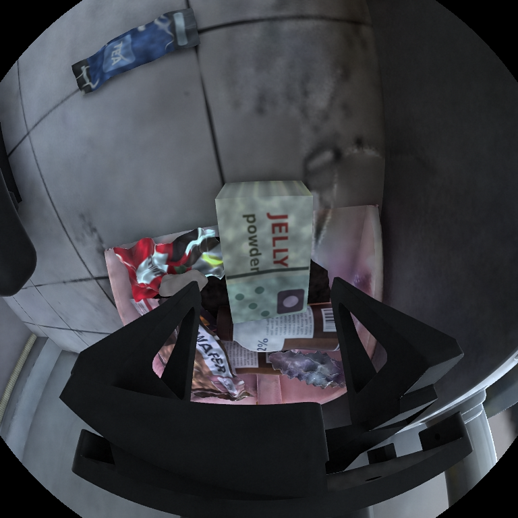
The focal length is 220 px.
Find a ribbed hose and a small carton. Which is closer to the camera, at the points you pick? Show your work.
Ribbed hose: at (32, 340), depth: about 35.0 cm
Small carton: at (262, 249), depth: about 14.4 cm
Depths: 14.4 < 35.0
Closer to the camera: small carton
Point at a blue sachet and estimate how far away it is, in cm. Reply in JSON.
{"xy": [176, 28], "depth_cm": 7.8}
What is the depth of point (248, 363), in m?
0.235
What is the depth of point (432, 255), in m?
0.104
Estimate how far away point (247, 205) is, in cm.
12.7
